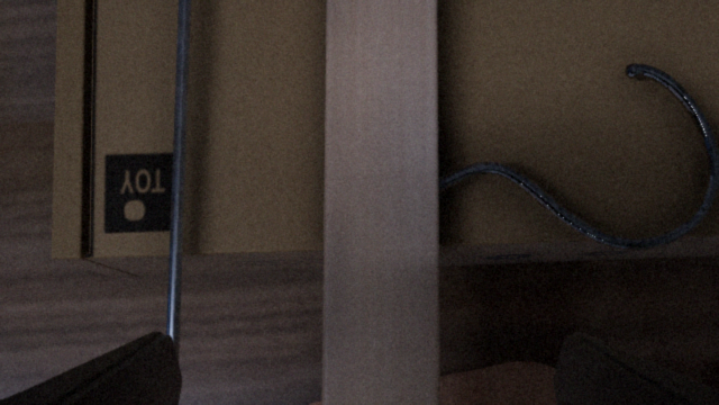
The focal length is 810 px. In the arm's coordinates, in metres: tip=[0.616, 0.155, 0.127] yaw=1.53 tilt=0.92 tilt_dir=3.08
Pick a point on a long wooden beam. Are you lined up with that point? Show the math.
Long wooden beam: pixel (382, 194)
Where the gripper would land, going straight down: (354, 348)
Gap right in the picture ≈ 0.007 m
Gap up in the picture ≈ 0.036 m
Picture right, in the arm's axes = (cos(yaw), sin(yaw)) = (cos(1.53), sin(1.53)) = (0.041, 0.999)
Picture up, in the arm's axes = (-sin(yaw), cos(yaw)) = (-0.999, 0.041)
Move = gap right · picture right + gap up · picture up = 0.007 · (0.041, 0.999) + 0.036 · (-0.999, 0.041) = (-0.036, 0.008) m
Goal = tip + move = (0.616, 0.155) + (-0.036, 0.008) = (0.580, 0.163) m
Distance to move = √((-0.036)² + 0.008²) = 0.037 m
Lined up (within 0.02 m)? 0.037 ≥ 0.02, so no
